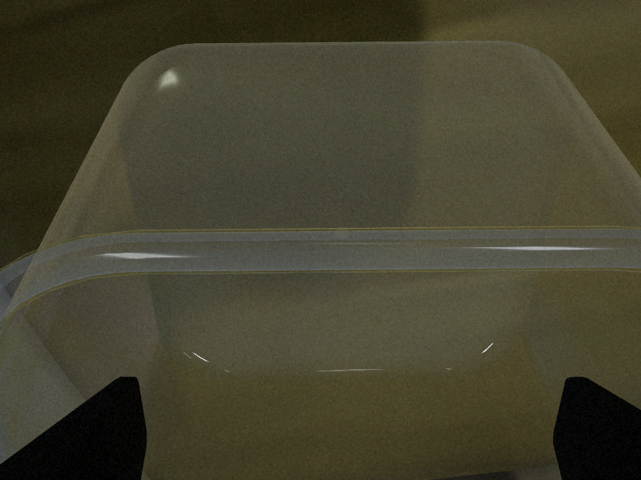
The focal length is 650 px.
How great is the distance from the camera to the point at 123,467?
96mm

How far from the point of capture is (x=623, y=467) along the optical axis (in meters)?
0.085

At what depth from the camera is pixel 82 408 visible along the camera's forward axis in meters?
0.089

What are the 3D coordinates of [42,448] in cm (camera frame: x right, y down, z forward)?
(-3.3, 2.5, 7.7)

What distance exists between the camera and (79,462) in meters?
0.079

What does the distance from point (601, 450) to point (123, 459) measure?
6.8 centimetres

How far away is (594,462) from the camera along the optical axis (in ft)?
0.305

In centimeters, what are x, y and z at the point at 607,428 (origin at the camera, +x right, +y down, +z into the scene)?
(3.9, 2.5, 8.9)

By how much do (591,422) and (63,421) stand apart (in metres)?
0.073

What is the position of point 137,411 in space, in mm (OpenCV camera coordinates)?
(-29, 27, 103)

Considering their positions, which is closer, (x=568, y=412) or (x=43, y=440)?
(x=43, y=440)

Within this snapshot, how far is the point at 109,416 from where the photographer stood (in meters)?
0.088

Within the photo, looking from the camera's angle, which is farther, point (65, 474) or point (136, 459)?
point (136, 459)

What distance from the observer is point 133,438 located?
101mm

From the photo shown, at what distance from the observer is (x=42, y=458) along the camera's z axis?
7.4 cm

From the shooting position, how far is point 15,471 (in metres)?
0.071

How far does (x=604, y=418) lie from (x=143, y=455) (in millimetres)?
70

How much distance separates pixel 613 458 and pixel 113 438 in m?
0.068

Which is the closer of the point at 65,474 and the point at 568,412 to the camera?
the point at 65,474
